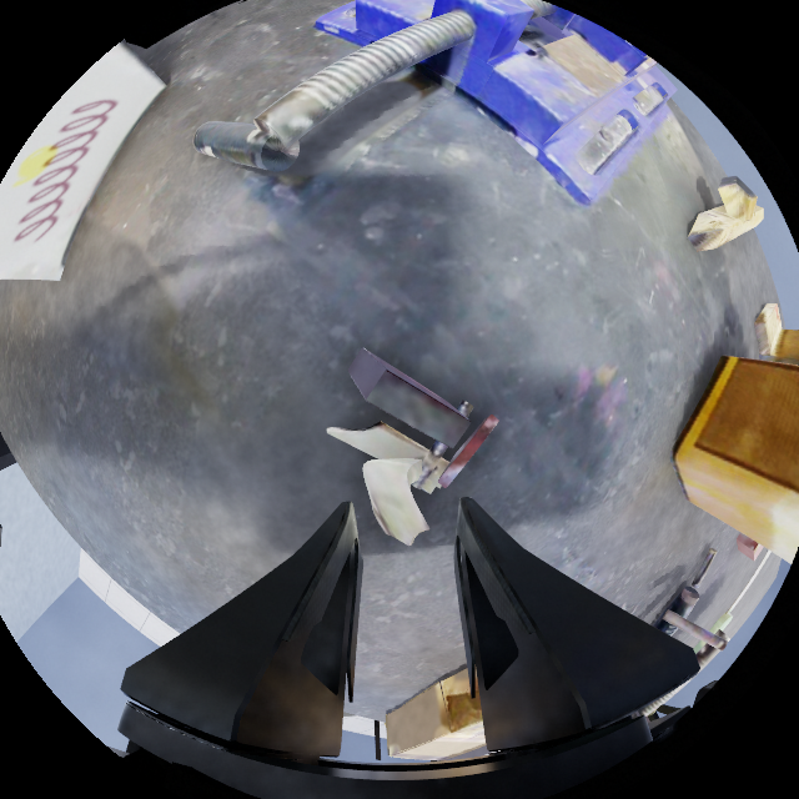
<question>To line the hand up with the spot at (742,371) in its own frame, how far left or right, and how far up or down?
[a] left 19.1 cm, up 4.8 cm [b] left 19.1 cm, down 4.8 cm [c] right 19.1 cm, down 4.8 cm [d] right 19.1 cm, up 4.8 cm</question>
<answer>d</answer>
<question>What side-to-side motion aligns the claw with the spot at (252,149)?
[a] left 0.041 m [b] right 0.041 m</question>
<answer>a</answer>
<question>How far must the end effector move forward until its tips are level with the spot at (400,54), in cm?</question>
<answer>1.6 cm</answer>
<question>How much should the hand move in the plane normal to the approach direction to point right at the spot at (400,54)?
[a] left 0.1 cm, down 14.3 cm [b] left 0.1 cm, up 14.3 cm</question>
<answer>b</answer>
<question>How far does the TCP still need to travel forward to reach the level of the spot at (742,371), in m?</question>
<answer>0.023 m</answer>
